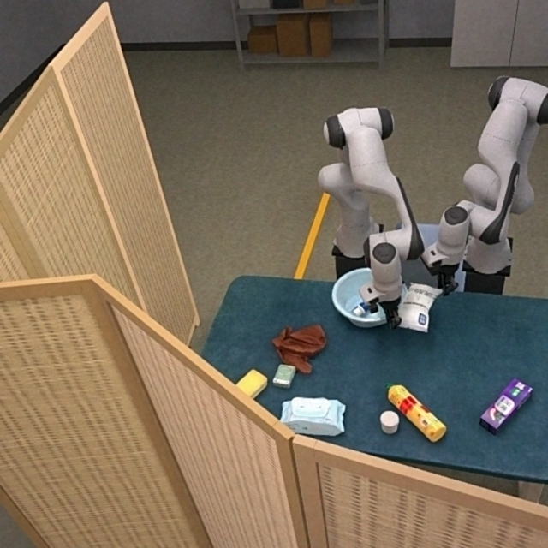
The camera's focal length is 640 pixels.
[request] What is the distance between the camera and the yellow bottle at (416, 413)? Tell me briefly.
[reply] 1.90 metres, roughly.
[request] Give me the direct distance from the white pack at (423, 297) to the purple box at (498, 413). Answer in a sentence.
[reply] I get 0.44 metres.
[request] What is the Euclidean distance between the small green soap box at (288, 372) and the brown cloth at (294, 352)? Tell me briefly.
[reply] Close to 0.08 metres.
[request] What's the camera's distance to the light blue wet wipes pack at (310, 418)? Tell me briefly.
[reply] Around 1.92 metres.
